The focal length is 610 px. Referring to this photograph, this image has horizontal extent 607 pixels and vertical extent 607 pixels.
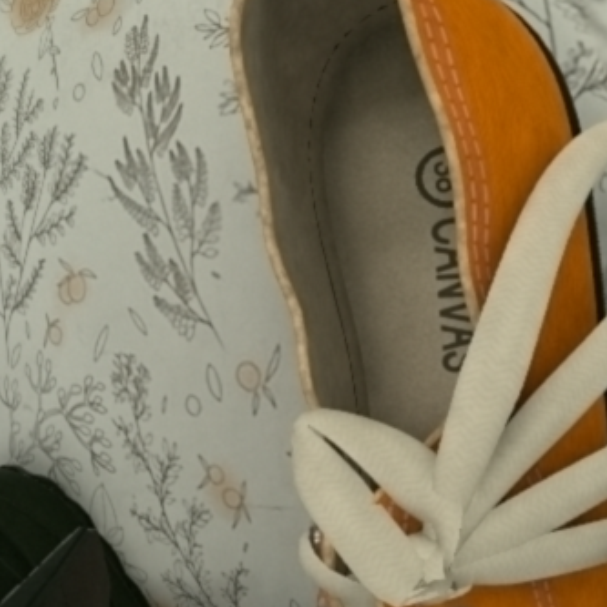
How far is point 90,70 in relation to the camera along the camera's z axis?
7.70 inches

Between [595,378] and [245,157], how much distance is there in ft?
0.39

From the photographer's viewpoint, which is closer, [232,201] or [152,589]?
[232,201]

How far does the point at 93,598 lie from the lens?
0.270ft

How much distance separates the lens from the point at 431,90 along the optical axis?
0.273 feet

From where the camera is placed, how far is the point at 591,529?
83 millimetres

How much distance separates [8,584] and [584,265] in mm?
191

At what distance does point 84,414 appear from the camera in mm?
207

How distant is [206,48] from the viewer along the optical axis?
0.18m

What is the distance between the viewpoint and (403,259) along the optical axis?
0.463 ft

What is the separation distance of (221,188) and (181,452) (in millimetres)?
84

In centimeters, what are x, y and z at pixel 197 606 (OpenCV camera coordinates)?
(-3.9, 10.5, 19.4)

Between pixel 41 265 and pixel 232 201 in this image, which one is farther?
pixel 41 265

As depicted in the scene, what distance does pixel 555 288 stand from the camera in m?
0.10

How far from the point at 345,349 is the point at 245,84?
0.221 feet

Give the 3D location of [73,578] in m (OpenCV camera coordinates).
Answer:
(-0.034, 0.037, 0.077)
